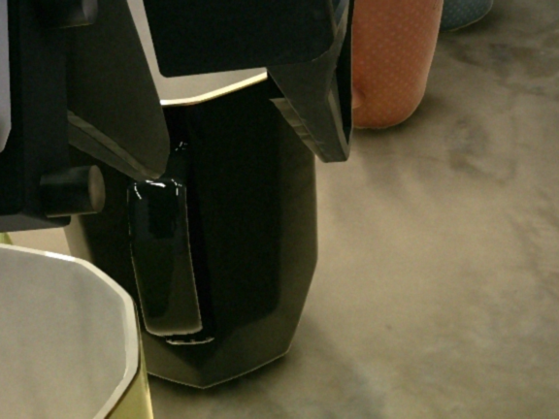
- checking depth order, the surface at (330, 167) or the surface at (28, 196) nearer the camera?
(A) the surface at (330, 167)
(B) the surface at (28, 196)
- B
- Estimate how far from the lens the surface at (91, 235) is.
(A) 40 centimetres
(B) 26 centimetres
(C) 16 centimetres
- A
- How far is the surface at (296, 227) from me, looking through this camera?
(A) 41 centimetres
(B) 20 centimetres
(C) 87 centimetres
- A
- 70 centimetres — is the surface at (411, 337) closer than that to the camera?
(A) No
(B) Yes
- B
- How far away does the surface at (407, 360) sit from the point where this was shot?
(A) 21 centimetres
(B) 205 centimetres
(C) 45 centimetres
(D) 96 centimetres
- C
